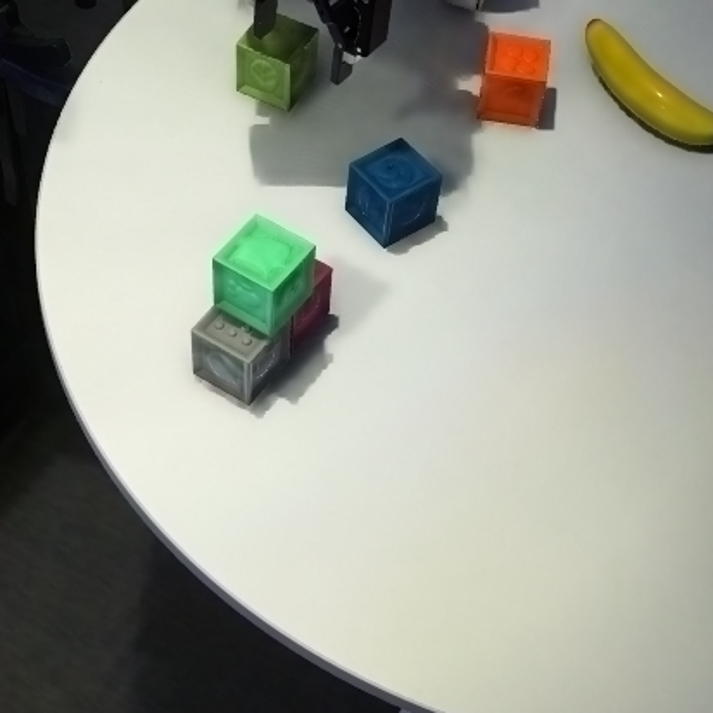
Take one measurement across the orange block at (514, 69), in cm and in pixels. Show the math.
Actual size ≈ 7.4 cm
Endpoints: (507, 123), (520, 36)
Size in pixels = √((520 − 507)² + (123 − 36)²) = 88 px
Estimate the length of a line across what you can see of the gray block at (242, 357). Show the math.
Actual size ≈ 7.7 cm
Endpoints: (191, 349), (285, 364)
Size in pixels = √((285 − 191)² + (364 − 349)²) = 95 px
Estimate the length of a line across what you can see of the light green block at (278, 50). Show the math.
Actual size ≈ 7.3 cm
Endpoints: (260, 99), (291, 19)
Size in pixels = √((291 − 260)² + (99 − 19)²) = 86 px
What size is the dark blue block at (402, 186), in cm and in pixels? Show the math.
Actual size ≈ 8.3 cm
Endpoints: (350, 215), (436, 169)
Size in pixels = √((436 − 350)² + (215 − 169)²) = 98 px
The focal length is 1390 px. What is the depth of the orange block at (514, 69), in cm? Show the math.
Distance = focal length × actual size / size in pixels = 1390 × 7.4 / 88 = 116.9 cm
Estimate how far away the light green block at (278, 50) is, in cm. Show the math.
Distance = focal length × actual size / size in pixels = 1390 × 7.3 / 86 = 118.0 cm
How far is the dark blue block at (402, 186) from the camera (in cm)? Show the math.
Distance = focal length × actual size / size in pixels = 1390 × 8.3 / 98 = 117.7 cm
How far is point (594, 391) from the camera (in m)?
1.081
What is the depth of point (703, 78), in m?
1.278
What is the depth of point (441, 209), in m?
1.176
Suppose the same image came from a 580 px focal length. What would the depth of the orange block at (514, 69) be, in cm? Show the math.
Distance = focal length × actual size / size in pixels = 580 × 7.4 / 88 = 48.8 cm
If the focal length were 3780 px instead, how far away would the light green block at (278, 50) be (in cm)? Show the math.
Distance = focal length × actual size / size in pixels = 3780 × 7.3 / 86 = 320.9 cm
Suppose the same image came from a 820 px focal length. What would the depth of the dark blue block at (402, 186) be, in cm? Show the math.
Distance = focal length × actual size / size in pixels = 820 × 8.3 / 98 = 69.4 cm
